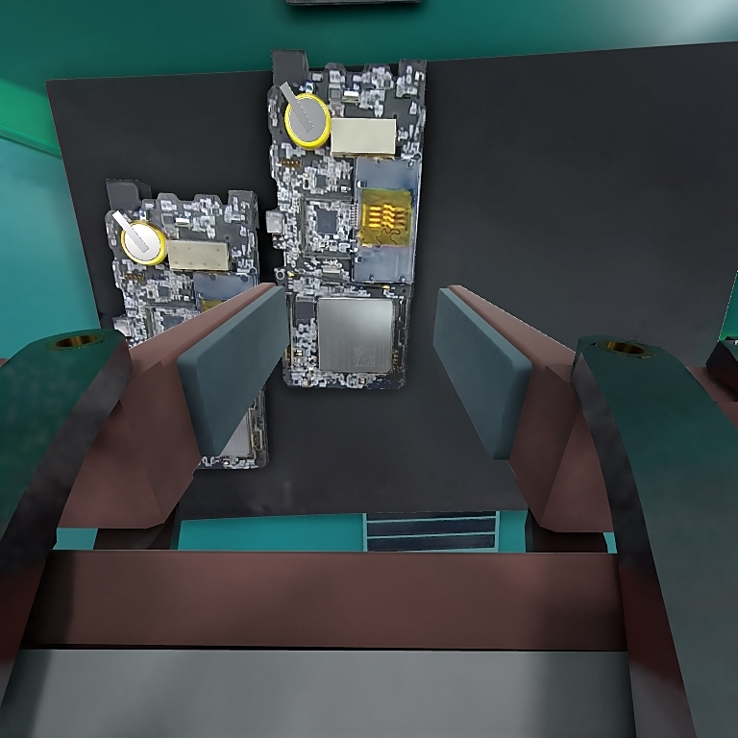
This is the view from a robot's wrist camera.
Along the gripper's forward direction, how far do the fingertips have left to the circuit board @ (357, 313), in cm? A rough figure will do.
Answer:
To be level with the circuit board @ (357, 313), the gripper must still advance 6 cm.
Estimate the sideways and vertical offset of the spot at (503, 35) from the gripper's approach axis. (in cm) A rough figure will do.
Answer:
Aligning the claw with the spot at (503, 35) in gripper coordinates takes 7 cm right and 11 cm up.
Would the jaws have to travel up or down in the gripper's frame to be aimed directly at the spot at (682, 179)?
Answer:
In the gripper's own frame, pointing straight at the spot at (682, 179) requires the gripper to move up.
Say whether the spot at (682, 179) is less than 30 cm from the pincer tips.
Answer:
Yes.
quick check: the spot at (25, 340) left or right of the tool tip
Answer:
Measured against the claw, the spot at (25, 340) lies left.
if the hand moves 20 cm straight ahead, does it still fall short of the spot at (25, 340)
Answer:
No.
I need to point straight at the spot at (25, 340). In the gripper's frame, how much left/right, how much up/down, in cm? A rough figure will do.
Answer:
To line the gripper up with the spot at (25, 340) in its own frame, it should move 21 cm left and 4 cm down.
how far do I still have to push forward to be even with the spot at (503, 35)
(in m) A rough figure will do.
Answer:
The axial distance from the jaws to the spot at (503, 35) is 0.12 m.
